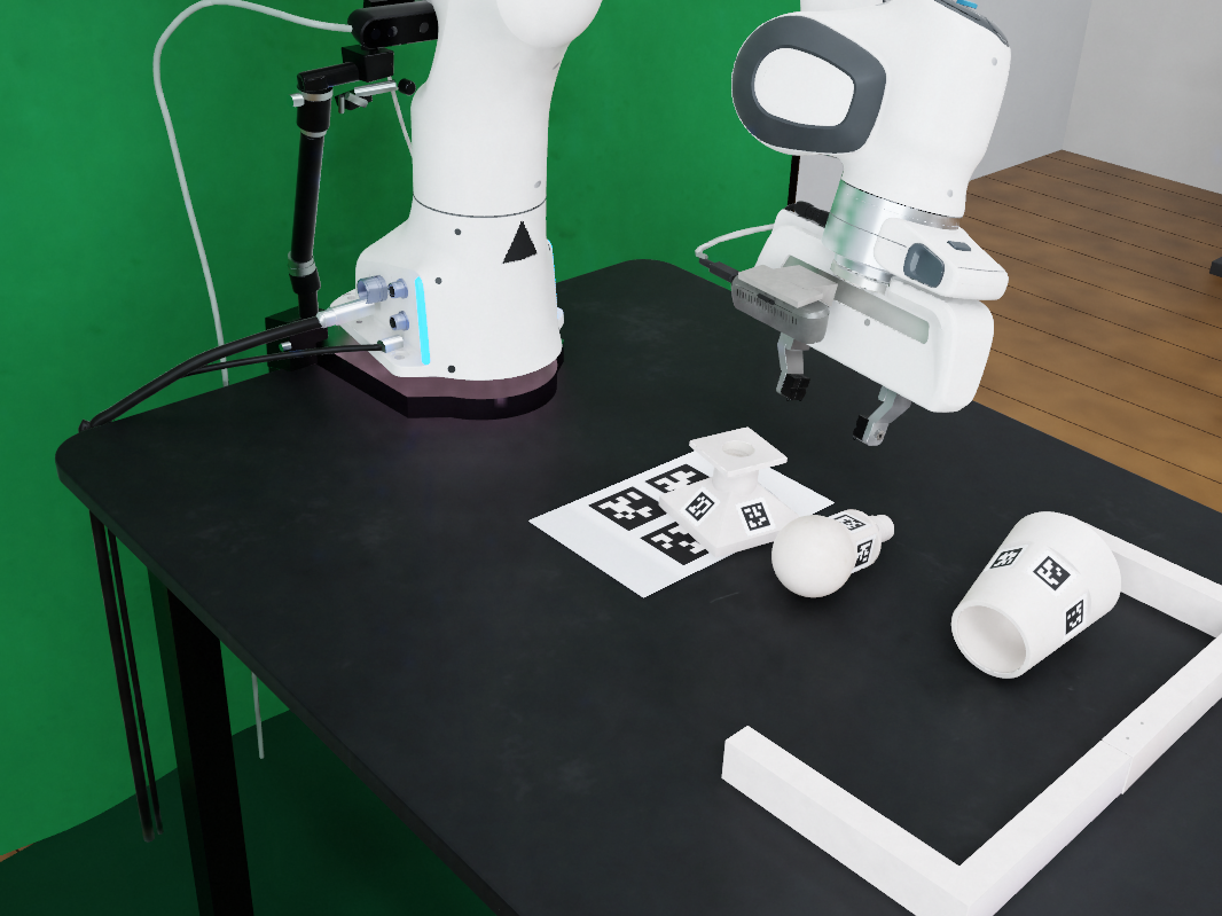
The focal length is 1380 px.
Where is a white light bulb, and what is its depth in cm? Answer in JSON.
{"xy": [840, 541], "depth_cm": 96.0}
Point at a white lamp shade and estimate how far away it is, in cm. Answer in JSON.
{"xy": [1021, 578], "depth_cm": 90.2}
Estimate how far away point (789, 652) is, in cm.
92.9
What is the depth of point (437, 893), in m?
1.651
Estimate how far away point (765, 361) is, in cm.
133.1
